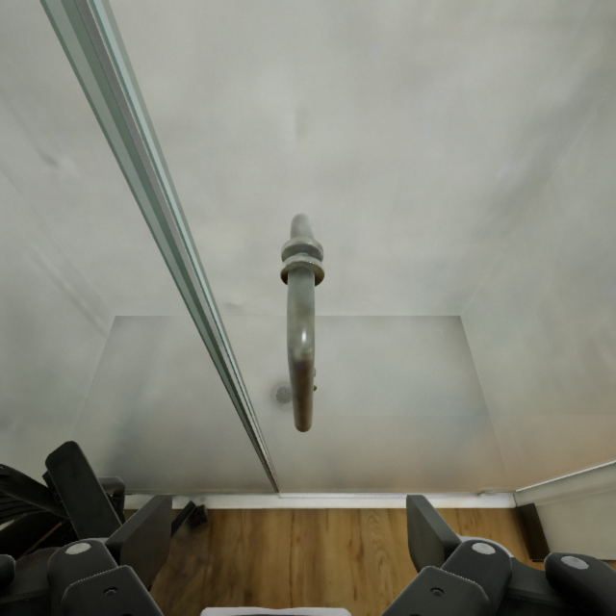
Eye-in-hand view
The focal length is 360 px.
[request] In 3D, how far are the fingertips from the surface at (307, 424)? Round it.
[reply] 20 centimetres
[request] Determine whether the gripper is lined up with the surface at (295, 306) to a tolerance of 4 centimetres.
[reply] no
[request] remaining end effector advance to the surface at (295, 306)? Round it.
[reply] 7 centimetres
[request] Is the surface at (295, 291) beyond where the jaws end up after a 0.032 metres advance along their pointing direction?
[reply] yes
